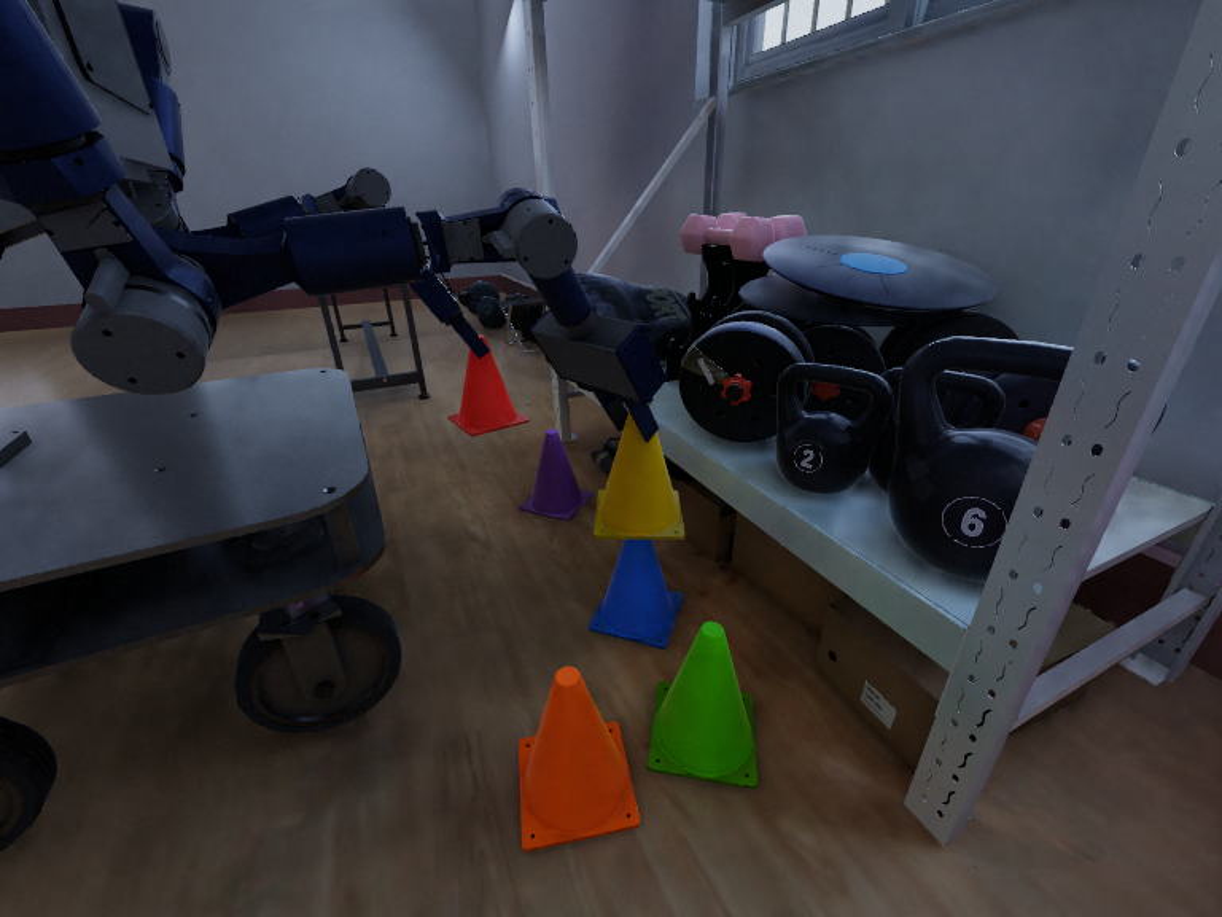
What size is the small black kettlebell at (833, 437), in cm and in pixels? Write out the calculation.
Actual span ≈ 16.5 cm
Edges: (832, 493), (836, 366)
Span in the image = √((836 - 832)² + (493 - 366)²) = 127 px
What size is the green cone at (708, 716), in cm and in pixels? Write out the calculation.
Actual span ≈ 19.0 cm
Edges: (701, 779), (720, 625)
Span in the image = √((720 - 701)² + (779 - 625)²) = 155 px
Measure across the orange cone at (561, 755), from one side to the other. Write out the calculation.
Actual span ≈ 12.7 cm
Edges: (519, 765), (622, 743)
Span in the image = √((622 - 519)² + (765 - 743)²) = 105 px
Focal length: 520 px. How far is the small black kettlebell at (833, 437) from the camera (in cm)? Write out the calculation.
Distance from the camera = focal length · actual span / span in the image = 520 · 16.5 / 127 = 67.6 cm
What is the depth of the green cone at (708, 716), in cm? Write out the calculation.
Distance from the camera = focal length · actual span / span in the image = 520 · 19.0 / 155 = 63.7 cm
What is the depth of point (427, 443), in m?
1.488
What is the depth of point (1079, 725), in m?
0.664
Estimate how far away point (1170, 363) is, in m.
0.316
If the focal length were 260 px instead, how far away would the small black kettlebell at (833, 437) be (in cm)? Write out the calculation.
Distance from the camera = focal length · actual span / span in the image = 260 · 16.5 / 127 = 33.8 cm
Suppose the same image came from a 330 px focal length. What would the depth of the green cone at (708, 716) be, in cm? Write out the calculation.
Distance from the camera = focal length · actual span / span in the image = 330 · 19.0 / 155 = 40.5 cm
